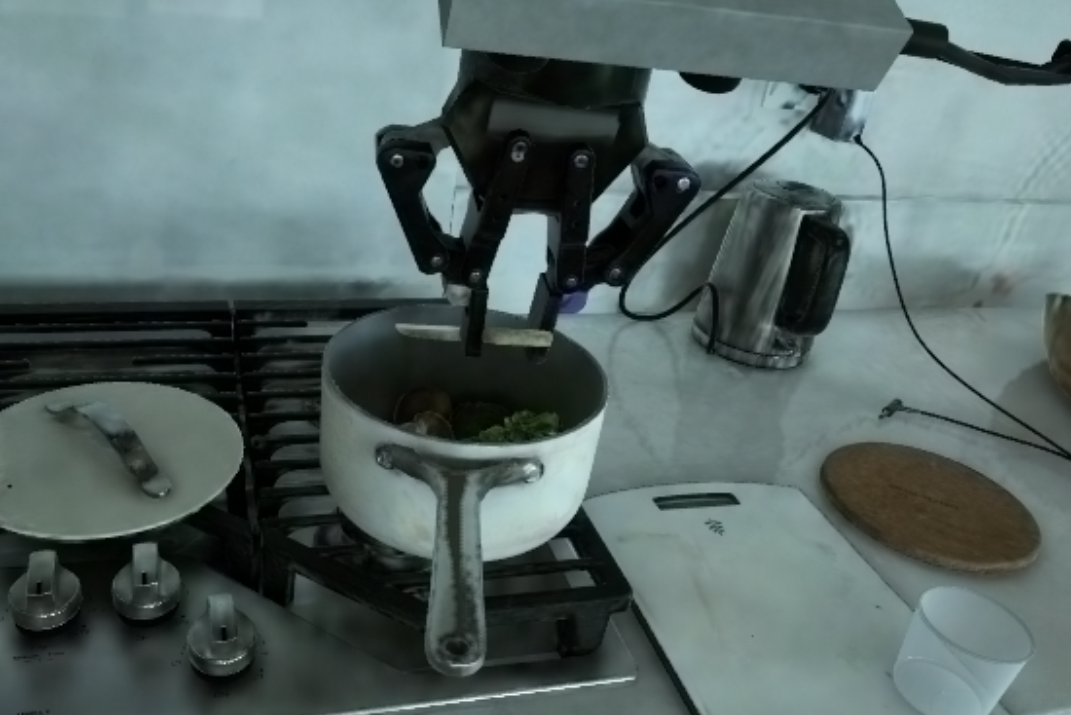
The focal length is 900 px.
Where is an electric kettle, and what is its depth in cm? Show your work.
Position in the image: (791, 262)
Edges: (752, 352), (808, 185)
Apparent size = √((808 - 752)² + (352 - 185)²) = 176 px
True size ≈ 19.3 cm
Distance from the camera = focal length · true size / apparent size = 900 · 19.3 / 176 = 98.7 cm
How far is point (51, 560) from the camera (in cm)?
56.6
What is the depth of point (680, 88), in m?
1.024
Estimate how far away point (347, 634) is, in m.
0.630
